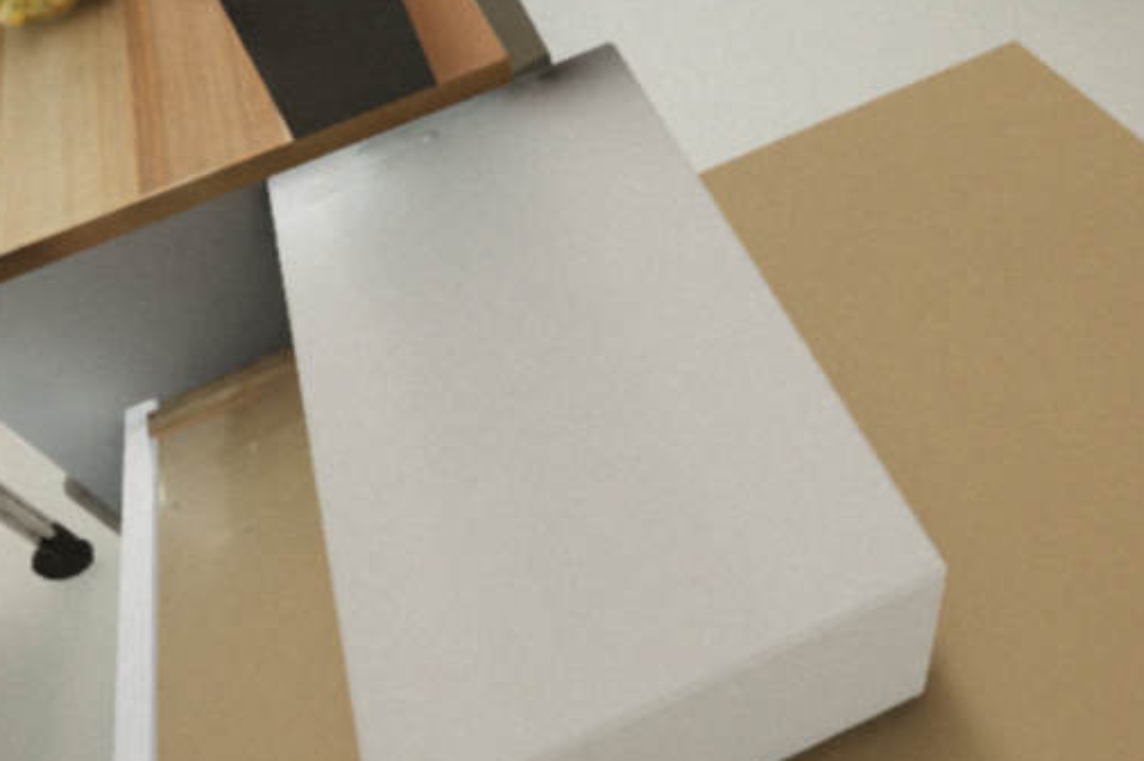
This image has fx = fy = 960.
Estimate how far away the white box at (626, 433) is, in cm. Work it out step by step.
Physical span ≈ 16.0 cm
Opposite edges: (328, 553), (815, 358)
Apparent span = √((815 - 328)² + (553 - 358)²) = 525 px
Depth = focal length × physical span / apparent span = 960 × 16.0 / 525 = 29.3 cm
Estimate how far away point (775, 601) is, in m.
0.257
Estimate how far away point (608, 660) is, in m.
0.254
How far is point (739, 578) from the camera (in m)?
0.263
